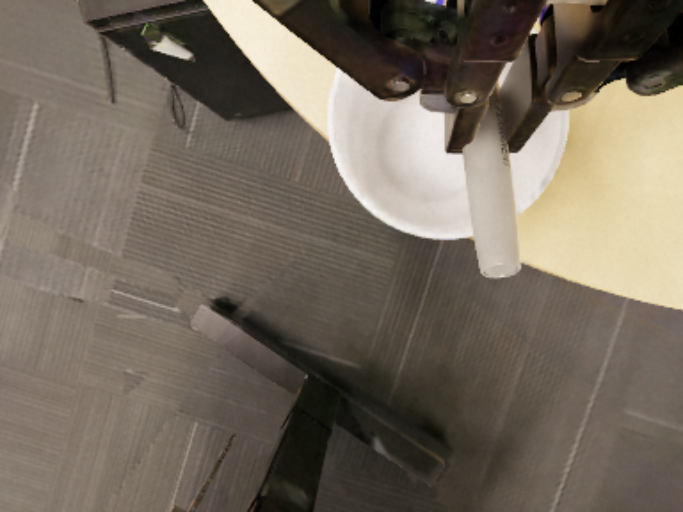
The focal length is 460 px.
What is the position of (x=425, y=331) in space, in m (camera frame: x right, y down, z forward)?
(0.196, 0.173, 1.045)

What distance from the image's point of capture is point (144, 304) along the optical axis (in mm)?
1091

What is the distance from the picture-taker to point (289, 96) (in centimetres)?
31.7

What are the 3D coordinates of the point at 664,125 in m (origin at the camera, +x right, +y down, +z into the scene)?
(0.218, -0.088, 0.298)

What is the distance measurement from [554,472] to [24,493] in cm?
125.2

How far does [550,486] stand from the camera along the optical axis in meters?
1.045

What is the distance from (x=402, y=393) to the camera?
3.471 ft

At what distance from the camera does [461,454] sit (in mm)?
1057

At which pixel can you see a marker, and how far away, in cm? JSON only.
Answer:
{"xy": [495, 226], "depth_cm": 13.6}

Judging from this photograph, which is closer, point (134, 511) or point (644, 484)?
point (644, 484)

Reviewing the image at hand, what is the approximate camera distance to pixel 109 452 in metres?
1.121

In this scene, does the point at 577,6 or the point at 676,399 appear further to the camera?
the point at 676,399

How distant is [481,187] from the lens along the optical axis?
14.3 centimetres

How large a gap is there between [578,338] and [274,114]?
0.855 meters

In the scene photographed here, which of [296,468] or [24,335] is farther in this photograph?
[24,335]

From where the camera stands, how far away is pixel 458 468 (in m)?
1.059

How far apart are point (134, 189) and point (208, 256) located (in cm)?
22.6

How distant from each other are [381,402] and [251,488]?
1.211 ft
